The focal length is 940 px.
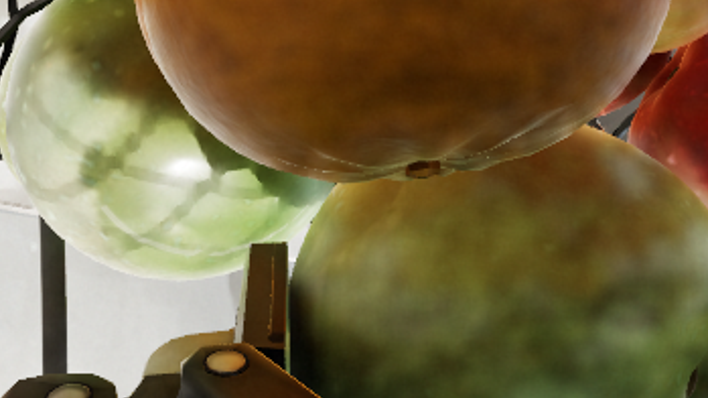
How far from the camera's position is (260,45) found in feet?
0.249

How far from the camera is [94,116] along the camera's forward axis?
17.6 cm

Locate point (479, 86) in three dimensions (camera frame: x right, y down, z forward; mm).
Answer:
(10, -9, 76)

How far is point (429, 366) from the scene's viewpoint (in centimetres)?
12.4

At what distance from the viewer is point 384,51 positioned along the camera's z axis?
0.239ft

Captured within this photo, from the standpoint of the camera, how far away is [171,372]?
12.4cm

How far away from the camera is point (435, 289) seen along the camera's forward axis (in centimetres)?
12.5

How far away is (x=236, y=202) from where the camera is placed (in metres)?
0.189

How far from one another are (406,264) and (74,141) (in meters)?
0.081

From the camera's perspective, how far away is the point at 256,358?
11.7 cm

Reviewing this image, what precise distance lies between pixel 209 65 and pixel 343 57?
1.3 cm

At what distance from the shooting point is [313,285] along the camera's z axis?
0.137 metres

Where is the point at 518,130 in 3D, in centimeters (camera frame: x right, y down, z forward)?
(1.4, -0.6, 8.3)

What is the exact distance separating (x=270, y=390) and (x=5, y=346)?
374 millimetres

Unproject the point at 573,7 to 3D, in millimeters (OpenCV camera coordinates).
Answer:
(17, -15, 74)
